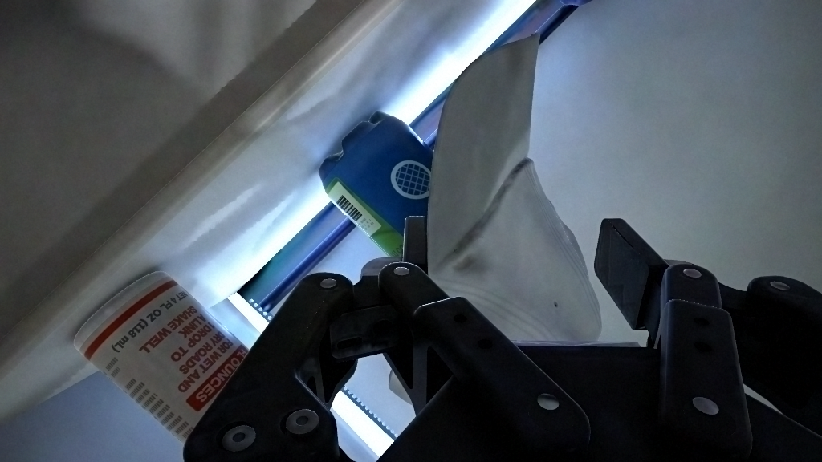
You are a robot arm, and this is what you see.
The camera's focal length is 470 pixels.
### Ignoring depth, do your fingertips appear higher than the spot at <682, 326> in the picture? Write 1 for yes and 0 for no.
1.

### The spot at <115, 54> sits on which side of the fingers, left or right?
Left, judging by the image.

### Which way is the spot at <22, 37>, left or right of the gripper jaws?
I'm going with left.

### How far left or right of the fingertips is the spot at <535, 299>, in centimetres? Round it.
Probably 3cm right.

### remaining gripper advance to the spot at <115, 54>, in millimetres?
Approximately 20mm.

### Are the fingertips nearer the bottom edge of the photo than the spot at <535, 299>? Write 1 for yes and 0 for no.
0.

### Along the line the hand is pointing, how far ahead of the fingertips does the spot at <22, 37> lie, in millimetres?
Approximately 18mm.

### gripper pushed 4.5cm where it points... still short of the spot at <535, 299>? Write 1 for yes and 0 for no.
1

